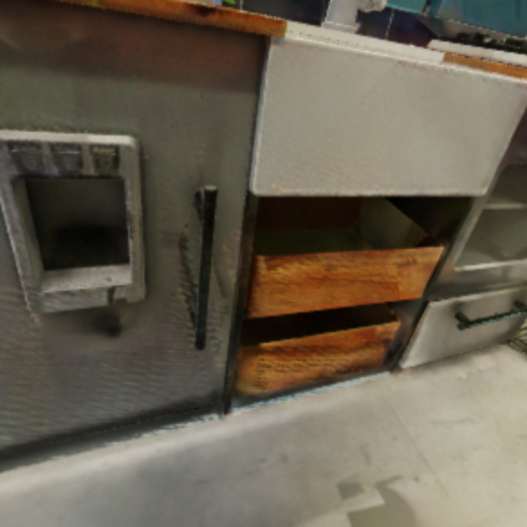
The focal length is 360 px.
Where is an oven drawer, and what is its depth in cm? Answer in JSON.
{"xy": [450, 334], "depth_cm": 71.1}
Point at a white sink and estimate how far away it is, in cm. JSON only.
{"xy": [316, 91], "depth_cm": 34.9}
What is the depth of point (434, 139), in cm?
43.4
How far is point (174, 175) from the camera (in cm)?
35.4
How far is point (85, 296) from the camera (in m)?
0.375
